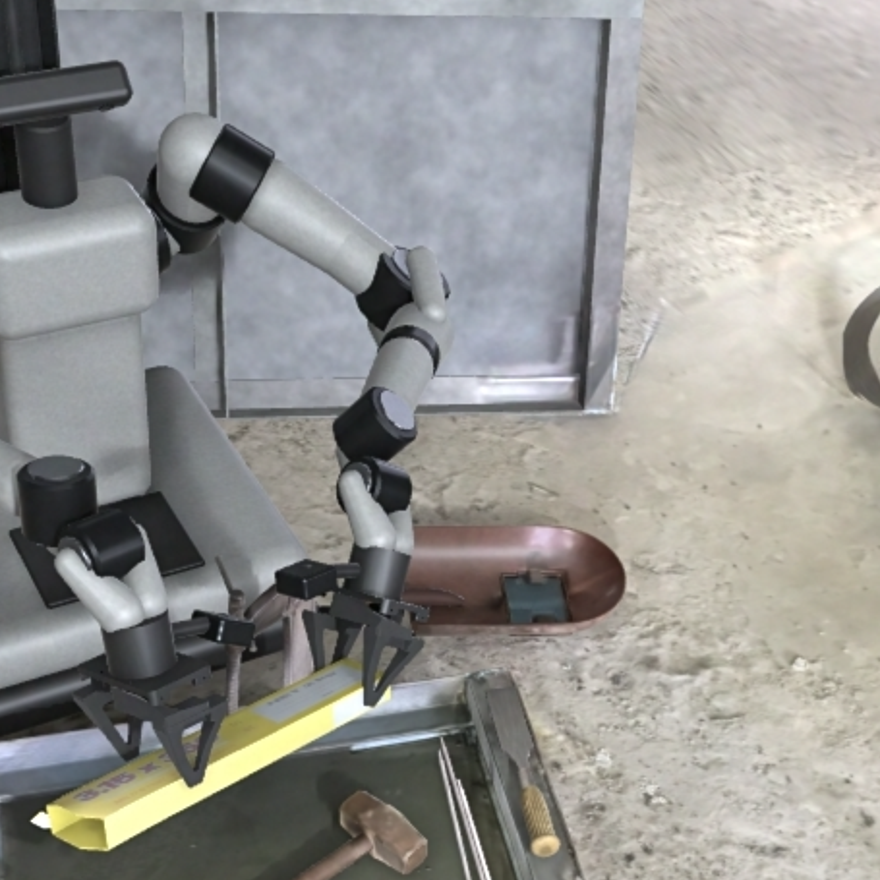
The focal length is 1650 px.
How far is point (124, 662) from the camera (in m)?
1.346
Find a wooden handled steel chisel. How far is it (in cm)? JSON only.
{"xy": [513, 743], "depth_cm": 186.0}
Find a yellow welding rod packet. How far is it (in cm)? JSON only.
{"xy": [238, 745], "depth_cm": 143.3}
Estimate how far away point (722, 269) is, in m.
2.992
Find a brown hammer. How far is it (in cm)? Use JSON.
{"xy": [385, 834], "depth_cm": 178.5}
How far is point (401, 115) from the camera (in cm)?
242.5
